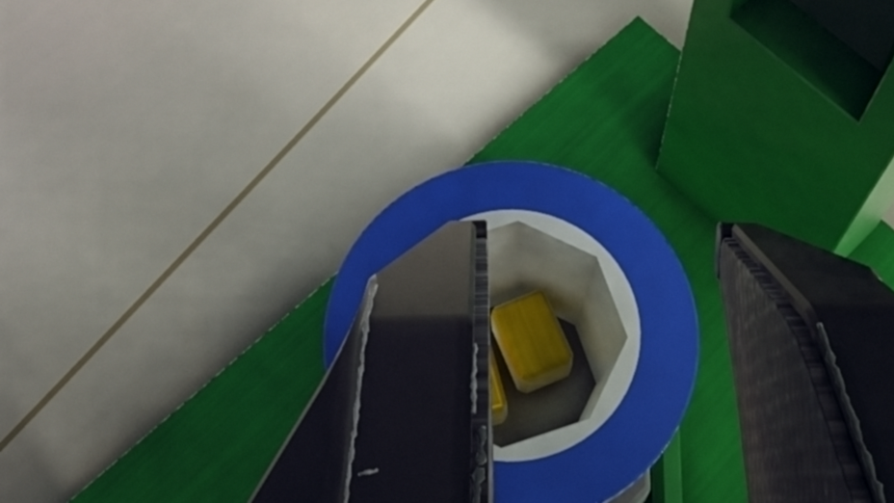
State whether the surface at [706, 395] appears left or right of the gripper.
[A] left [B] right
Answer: B
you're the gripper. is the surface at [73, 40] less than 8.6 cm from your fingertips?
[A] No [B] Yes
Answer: A
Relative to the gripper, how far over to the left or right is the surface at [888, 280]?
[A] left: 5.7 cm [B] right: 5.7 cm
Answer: B
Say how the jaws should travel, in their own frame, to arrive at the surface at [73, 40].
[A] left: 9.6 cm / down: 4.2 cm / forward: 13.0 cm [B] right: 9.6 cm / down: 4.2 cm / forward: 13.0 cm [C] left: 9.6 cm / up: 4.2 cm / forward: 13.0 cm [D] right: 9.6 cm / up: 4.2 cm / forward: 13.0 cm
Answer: A
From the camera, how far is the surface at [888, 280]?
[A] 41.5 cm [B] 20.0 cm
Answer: B
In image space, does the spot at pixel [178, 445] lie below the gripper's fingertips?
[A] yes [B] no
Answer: A
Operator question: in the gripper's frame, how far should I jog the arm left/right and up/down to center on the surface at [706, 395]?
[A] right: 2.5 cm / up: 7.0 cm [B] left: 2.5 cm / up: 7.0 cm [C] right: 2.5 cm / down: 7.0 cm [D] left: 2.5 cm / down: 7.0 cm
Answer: C
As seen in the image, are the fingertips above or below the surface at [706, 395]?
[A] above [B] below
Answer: A
